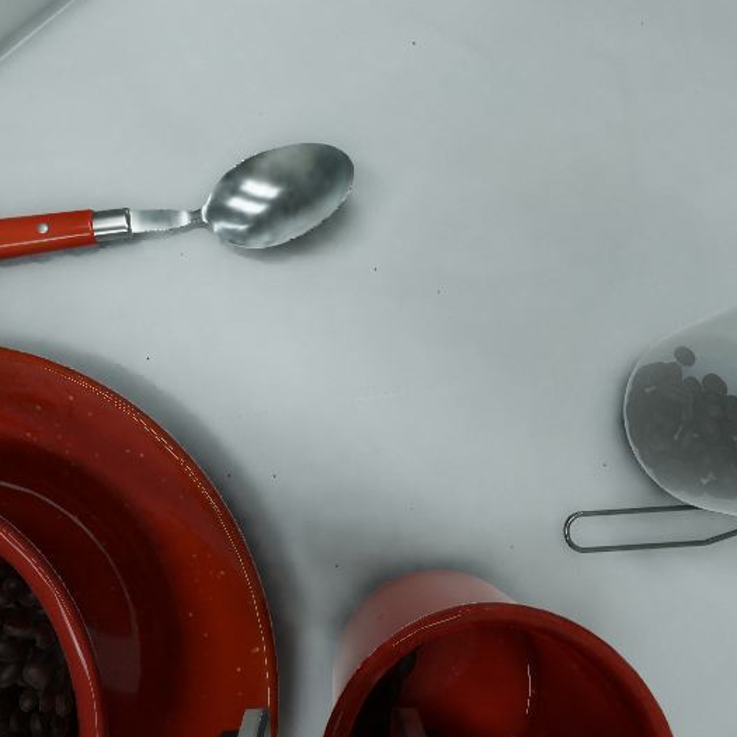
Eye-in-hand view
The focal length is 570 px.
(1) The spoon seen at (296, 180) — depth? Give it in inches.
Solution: approx. 9.2 inches
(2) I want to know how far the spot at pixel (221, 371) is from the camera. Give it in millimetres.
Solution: approx. 228 millimetres
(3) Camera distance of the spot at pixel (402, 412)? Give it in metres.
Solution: approx. 0.232 metres
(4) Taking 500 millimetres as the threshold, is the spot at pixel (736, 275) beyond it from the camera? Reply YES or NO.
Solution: NO
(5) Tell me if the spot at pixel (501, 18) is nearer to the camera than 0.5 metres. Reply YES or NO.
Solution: YES
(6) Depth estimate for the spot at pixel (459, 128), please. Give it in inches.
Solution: approx. 10.0 inches
